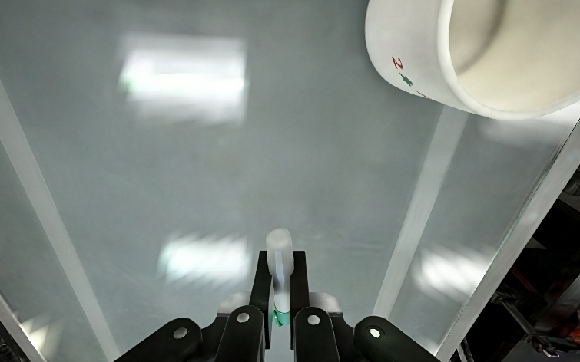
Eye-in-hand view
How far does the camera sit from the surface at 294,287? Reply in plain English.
I'd say 10.4cm.

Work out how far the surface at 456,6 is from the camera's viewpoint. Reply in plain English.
18.3cm, roughly.

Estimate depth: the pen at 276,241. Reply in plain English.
The pen at 276,241 sits about 8.9cm away.

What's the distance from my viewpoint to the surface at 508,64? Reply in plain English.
Around 16.6cm.

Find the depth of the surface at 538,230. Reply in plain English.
About 47.2cm.

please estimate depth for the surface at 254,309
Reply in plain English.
It's 8.9cm away.

